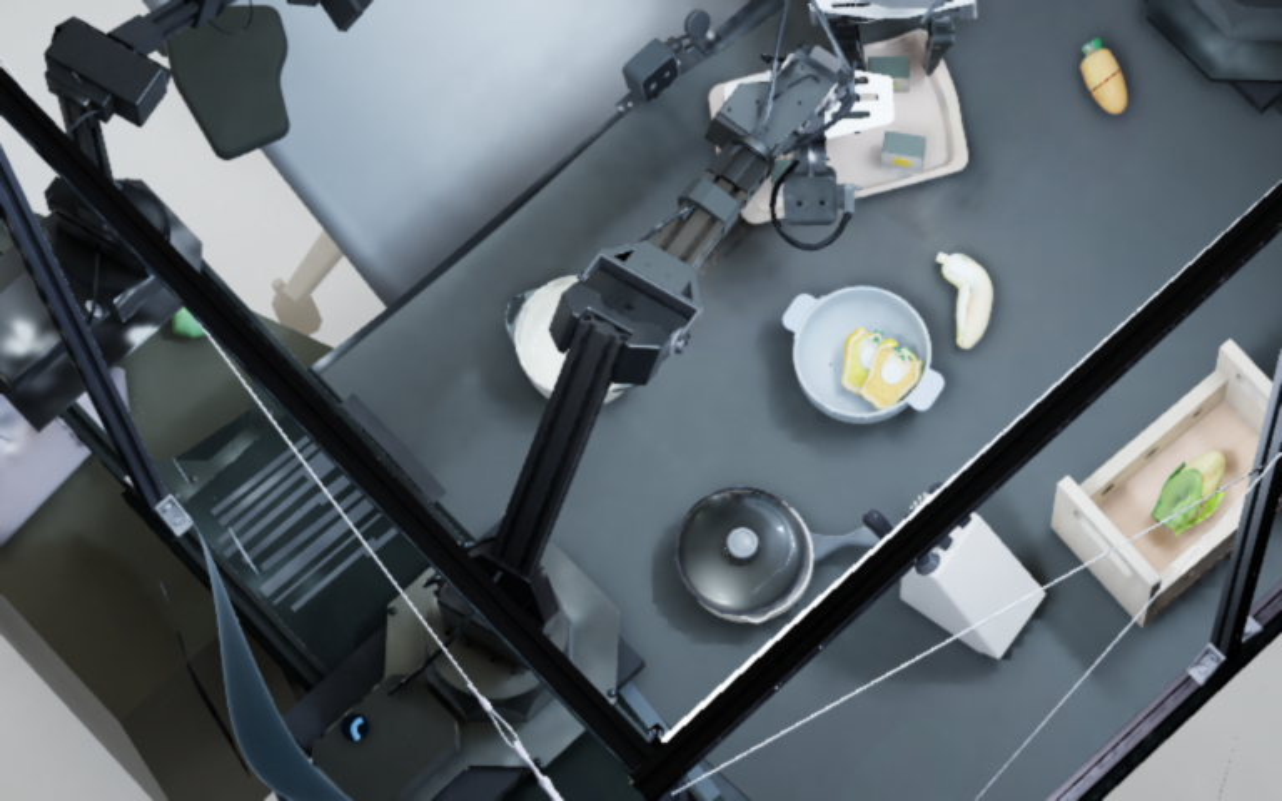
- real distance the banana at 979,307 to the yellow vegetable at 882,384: 0.11 m.
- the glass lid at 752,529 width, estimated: 0.12 m.
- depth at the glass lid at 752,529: 4.24 m.
